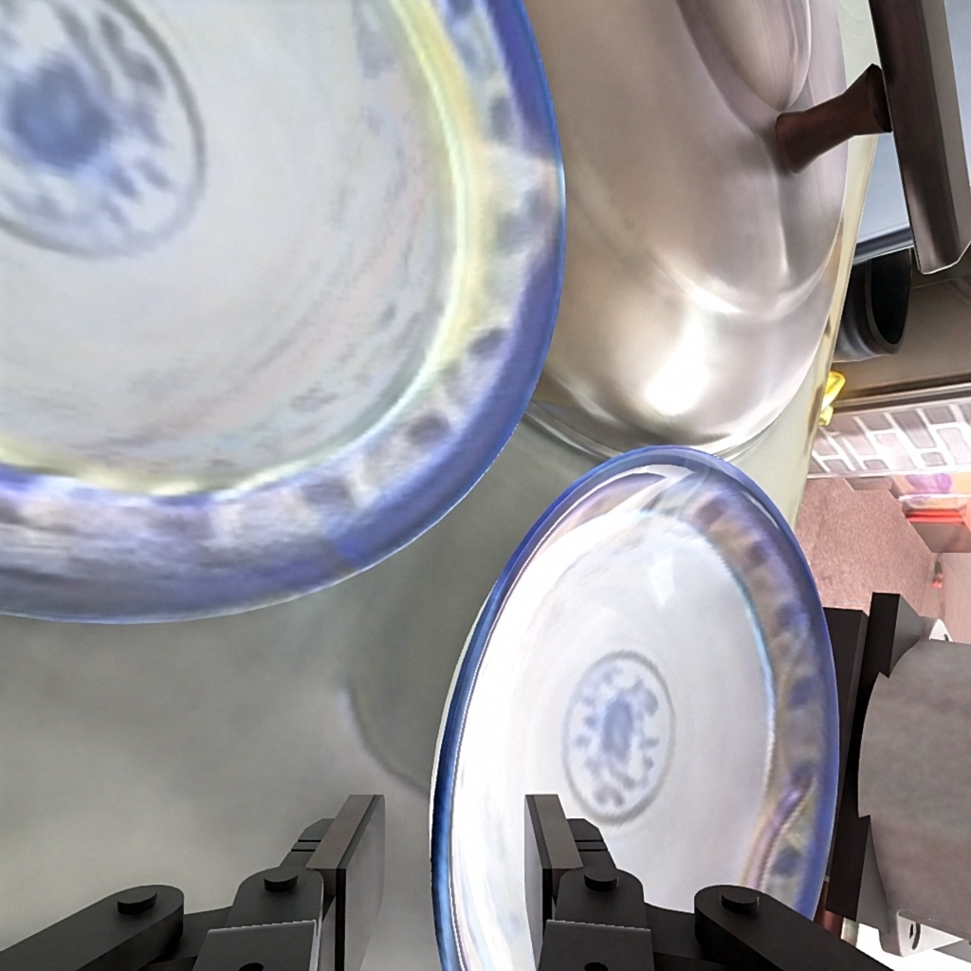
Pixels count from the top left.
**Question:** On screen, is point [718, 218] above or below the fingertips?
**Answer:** above

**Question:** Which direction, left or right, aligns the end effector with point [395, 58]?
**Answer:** left

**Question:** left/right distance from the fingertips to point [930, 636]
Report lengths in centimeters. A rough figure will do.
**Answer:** right 27 centimetres

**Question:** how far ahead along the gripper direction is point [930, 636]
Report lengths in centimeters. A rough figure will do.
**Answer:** about 27 centimetres

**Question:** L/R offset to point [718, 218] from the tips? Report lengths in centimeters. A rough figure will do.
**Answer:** right 8 centimetres

